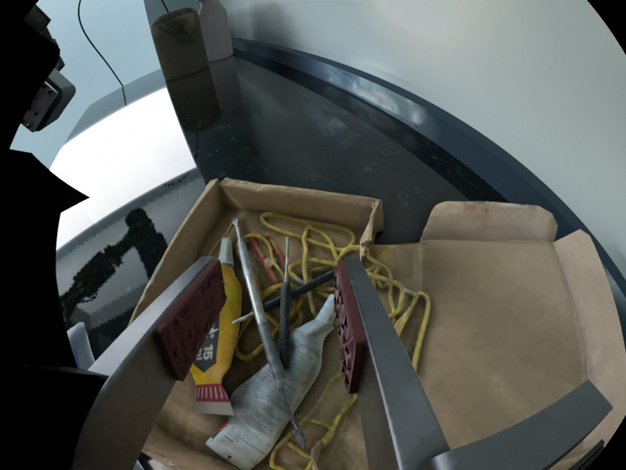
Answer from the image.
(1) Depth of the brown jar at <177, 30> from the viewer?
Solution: 0.384 m
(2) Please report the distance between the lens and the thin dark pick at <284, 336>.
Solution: 0.112 m
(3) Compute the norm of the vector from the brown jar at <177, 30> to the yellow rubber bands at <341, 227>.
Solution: 0.625 m
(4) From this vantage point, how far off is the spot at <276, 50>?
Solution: 0.447 m
